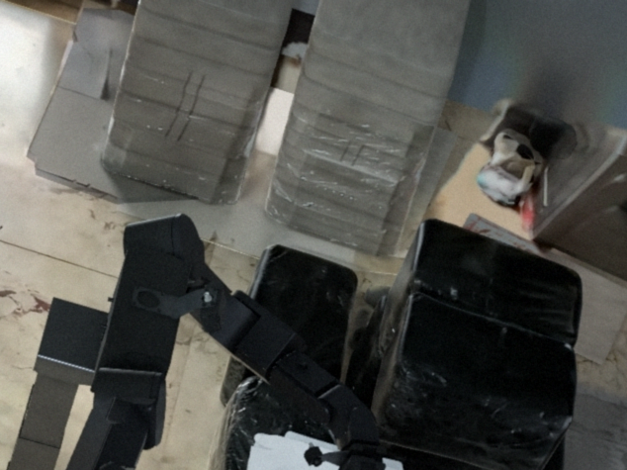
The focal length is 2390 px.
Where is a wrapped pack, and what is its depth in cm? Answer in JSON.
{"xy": [464, 381], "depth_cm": 482.0}
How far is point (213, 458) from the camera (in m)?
5.198
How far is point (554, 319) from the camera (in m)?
5.092
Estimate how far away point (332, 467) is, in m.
4.730
